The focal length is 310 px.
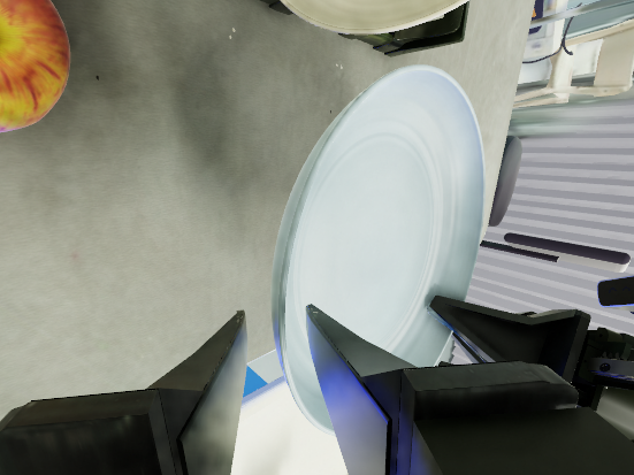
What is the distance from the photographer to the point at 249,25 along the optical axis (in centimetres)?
23.4

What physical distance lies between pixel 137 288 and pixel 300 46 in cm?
24.5

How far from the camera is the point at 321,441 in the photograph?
0.452 m

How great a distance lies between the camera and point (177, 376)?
76mm

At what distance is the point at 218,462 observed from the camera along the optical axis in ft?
0.252

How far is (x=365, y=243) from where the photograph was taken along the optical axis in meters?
0.184

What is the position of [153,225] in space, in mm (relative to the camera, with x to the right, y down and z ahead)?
(-119, -8, 212)

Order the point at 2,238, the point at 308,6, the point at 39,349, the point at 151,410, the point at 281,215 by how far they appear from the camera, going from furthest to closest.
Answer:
the point at 281,215 → the point at 308,6 → the point at 39,349 → the point at 2,238 → the point at 151,410

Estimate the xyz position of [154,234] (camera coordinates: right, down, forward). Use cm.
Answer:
(-11.9, -0.3, 21.3)

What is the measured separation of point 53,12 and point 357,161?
14.4 cm

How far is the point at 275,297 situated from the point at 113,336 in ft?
0.549

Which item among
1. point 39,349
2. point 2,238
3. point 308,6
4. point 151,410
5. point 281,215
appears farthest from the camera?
point 281,215

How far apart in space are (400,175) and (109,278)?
0.663 ft

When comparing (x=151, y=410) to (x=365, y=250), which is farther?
(x=365, y=250)

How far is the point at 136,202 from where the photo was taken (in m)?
0.199

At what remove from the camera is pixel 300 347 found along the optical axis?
0.518ft

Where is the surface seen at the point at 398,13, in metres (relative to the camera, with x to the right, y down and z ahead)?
(0.049, -0.140, 0.203)

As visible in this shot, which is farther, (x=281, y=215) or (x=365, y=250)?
(x=281, y=215)

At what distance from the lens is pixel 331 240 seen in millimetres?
162

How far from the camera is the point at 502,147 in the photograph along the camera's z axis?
768mm

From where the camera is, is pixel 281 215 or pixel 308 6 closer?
pixel 308 6

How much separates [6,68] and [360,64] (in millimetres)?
315

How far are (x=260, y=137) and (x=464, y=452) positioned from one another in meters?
0.256
